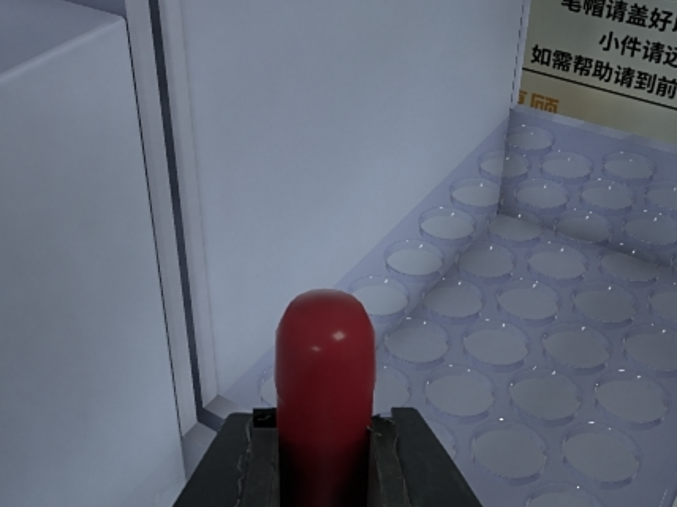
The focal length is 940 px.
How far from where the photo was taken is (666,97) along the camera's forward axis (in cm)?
34.6

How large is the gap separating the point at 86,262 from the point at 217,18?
0.043m

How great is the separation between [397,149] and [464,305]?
2.44 inches

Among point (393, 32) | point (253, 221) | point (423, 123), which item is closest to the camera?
point (253, 221)

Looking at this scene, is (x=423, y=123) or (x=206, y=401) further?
(x=423, y=123)

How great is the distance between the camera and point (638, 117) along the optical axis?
0.356 m

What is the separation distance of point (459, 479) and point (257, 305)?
108 millimetres

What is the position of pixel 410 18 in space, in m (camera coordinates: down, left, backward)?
(-0.051, -0.015, -0.203)

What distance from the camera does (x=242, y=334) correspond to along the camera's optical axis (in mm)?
185

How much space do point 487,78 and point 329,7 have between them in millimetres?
92

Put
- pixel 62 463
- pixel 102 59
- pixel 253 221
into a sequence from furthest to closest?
pixel 253 221 > pixel 62 463 > pixel 102 59

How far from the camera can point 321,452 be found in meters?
0.090

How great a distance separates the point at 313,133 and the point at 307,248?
1.04 inches

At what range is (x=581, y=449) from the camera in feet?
0.729

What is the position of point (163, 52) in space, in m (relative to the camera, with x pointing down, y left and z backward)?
(-0.030, 0.026, -0.137)

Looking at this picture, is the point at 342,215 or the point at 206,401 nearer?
the point at 206,401

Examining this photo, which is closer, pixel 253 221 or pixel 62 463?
pixel 62 463

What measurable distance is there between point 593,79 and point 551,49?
20 mm

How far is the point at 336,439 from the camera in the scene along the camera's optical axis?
3.50 inches

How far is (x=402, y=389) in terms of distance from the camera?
237 millimetres

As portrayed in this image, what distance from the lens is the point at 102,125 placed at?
0.129 m

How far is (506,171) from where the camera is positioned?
0.291m

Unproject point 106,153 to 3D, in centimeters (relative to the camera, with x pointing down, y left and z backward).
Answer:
(-1.4, 3.3, -13.1)
